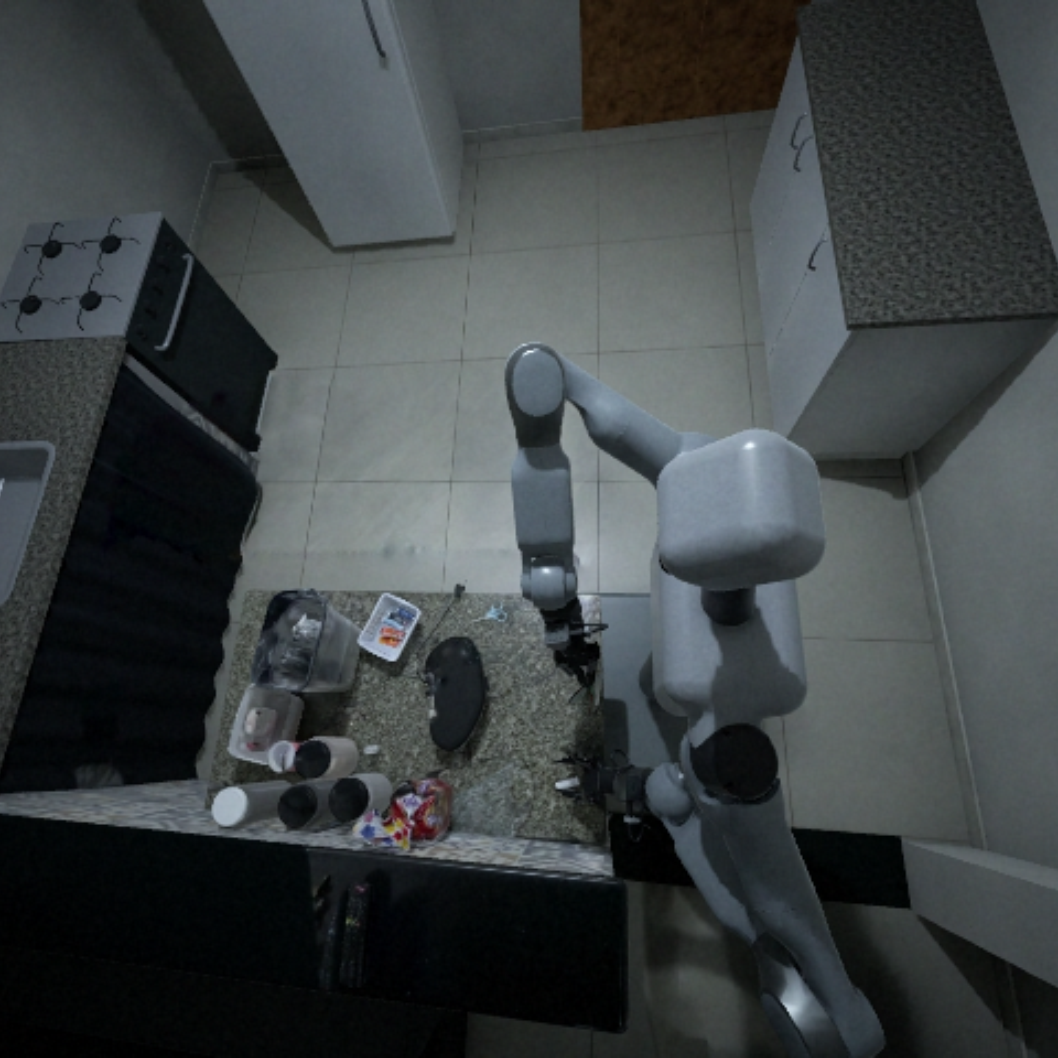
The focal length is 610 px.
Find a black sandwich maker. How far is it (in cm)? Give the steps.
Location: (457, 673)
Edges: (452, 637), (462, 744)
Span in the image = √((462 - 452)² + (744 - 637)²) = 107 px
Real span ≈ 25.2 cm
Depth = focal length × real span / span in the image = 610 × 25.2 / 107 = 143.7 cm
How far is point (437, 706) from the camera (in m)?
1.458
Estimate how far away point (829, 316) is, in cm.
173.5
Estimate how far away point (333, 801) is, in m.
1.328
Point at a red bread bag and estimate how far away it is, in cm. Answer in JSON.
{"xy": [426, 821], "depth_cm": 128.3}
